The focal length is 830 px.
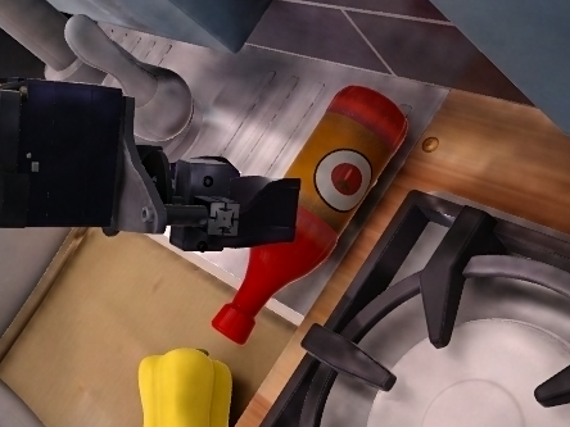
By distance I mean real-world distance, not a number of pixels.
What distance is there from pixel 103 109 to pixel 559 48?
14.6 cm

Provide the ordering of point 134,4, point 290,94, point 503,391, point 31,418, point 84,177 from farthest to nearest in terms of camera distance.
1. point 31,418
2. point 290,94
3. point 134,4
4. point 84,177
5. point 503,391

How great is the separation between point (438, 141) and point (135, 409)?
269 millimetres

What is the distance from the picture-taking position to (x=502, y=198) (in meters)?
0.310

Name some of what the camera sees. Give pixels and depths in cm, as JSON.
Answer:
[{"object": "tap lever", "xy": [164, 90], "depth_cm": 38.4}]

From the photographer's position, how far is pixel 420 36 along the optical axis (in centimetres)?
32.3

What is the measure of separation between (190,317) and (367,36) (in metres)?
0.236

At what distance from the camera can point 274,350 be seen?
0.463m

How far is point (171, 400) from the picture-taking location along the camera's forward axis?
426mm

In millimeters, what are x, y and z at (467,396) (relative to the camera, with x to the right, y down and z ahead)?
(56, 56, 257)

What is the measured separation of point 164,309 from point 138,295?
0.037 m

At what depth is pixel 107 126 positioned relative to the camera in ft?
0.899

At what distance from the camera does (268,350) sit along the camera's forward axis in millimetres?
465

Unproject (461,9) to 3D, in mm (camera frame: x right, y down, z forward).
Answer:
(42, -48, 199)

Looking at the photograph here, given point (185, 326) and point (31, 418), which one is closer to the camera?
point (185, 326)

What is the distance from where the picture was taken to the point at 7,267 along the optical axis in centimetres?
59.8

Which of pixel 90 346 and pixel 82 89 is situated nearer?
pixel 82 89

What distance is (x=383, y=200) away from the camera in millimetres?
343
